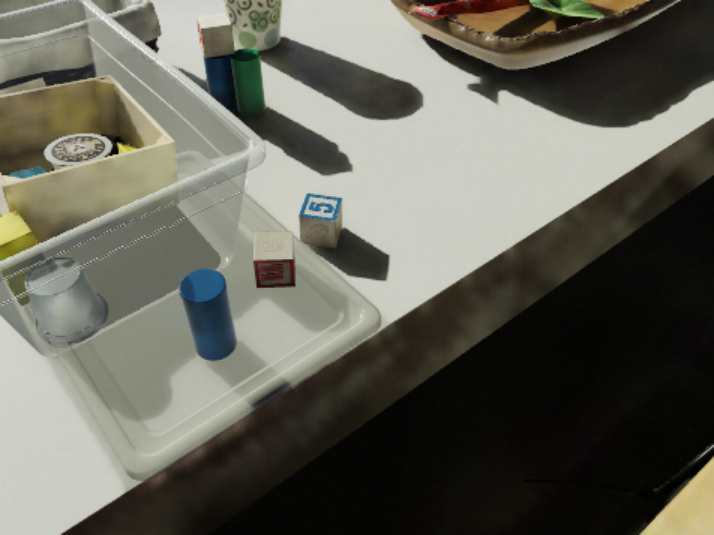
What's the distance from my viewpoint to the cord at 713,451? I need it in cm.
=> It's about 40.9 cm away.
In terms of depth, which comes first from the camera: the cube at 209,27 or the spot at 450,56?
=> The cube at 209,27 is closer to the camera.
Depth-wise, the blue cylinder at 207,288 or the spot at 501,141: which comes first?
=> The blue cylinder at 207,288 is closer.
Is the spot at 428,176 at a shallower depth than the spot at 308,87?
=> Yes
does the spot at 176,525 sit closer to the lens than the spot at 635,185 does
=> Yes
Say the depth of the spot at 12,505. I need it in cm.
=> About 33.3 cm from the camera.
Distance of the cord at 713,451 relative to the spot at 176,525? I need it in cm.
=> It comes to 35.7 cm.
